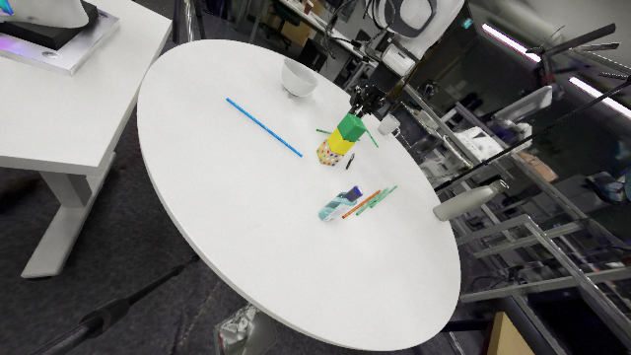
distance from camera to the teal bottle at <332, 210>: 0.39 metres
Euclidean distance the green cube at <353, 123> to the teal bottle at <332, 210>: 0.22 metres
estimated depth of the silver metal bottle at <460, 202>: 0.71 metres
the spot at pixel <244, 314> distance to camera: 0.81 metres
